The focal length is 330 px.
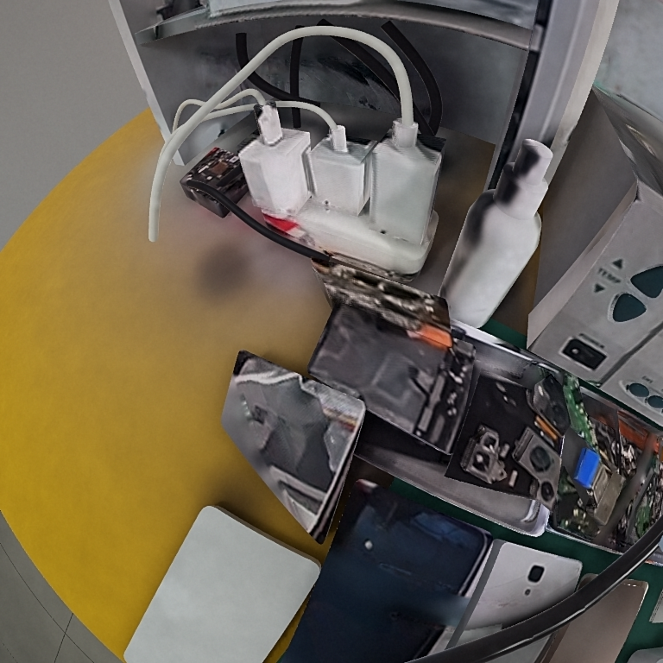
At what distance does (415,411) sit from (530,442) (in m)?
0.071

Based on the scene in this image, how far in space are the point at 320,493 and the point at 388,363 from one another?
0.079 m

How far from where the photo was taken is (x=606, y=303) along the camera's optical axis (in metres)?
0.115

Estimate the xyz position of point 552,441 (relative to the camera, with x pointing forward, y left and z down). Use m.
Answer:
(0.154, -0.130, 0.065)

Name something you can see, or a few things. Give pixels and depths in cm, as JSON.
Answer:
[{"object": "white phone", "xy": [222, 596], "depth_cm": 13.2}, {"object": "charger", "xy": [341, 189], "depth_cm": 20.3}, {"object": "grey angular block", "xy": [306, 451], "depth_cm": 15.9}, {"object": "hot air hose", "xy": [533, 633], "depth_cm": 9.1}]

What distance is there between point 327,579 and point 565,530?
145 mm

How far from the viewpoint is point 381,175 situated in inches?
6.69

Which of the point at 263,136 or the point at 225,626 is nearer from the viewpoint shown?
the point at 225,626

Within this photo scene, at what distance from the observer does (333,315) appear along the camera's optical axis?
19.7 centimetres

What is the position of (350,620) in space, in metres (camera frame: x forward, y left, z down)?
(0.122, -0.010, 0.149)

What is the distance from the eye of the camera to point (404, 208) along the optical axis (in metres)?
0.184

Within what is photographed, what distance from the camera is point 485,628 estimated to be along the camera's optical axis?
108 millimetres

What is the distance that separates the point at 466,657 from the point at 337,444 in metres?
0.131

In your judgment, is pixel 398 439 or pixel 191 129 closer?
pixel 191 129

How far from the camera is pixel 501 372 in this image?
0.187 m

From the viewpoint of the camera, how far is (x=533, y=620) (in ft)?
0.324

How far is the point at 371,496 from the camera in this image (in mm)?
153
